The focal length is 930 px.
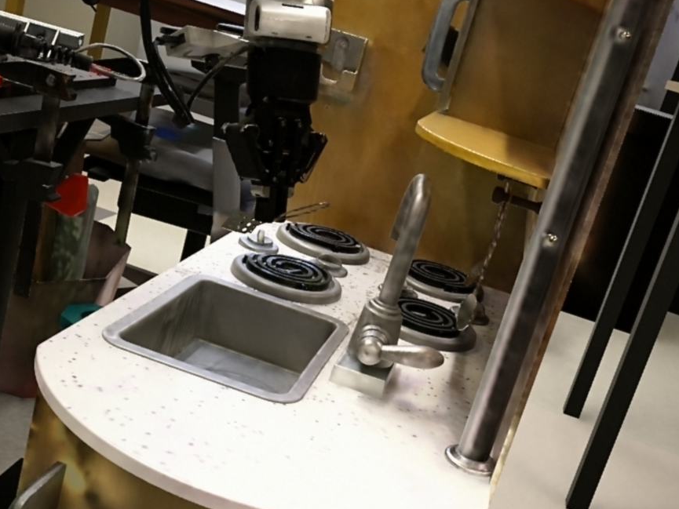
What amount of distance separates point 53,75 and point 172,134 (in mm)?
1345

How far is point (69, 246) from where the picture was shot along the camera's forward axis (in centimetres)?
177.5

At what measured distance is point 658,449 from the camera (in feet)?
8.147

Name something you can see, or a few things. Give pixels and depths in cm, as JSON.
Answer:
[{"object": "grey cable", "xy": [134, 59], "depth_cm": 119.0}, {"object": "sink basin", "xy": [190, 316], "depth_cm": 100.7}, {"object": "tap lever", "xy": [368, 353], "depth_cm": 83.0}, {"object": "tap spout", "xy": [408, 242], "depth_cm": 85.2}, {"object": "hanging metal ladle", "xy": [465, 316], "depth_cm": 92.2}]

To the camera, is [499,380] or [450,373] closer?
[499,380]

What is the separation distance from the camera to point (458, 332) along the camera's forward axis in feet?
3.460

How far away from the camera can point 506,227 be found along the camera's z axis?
4.322ft

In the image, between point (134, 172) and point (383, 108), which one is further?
point (383, 108)

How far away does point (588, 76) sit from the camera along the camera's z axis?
690mm

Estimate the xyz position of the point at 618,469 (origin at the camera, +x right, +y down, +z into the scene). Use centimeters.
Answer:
(69.1, 53.4, 228.0)

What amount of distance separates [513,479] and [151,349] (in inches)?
53.42

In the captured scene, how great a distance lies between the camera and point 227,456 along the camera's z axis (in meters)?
0.676

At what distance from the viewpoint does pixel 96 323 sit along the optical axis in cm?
83.8

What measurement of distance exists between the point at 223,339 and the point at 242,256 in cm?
12.0

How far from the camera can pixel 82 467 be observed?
823 mm

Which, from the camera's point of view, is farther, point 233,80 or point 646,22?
point 233,80

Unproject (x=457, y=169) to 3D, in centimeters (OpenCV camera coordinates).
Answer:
(16.7, -12.0, 131.5)

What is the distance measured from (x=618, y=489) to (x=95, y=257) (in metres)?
1.330
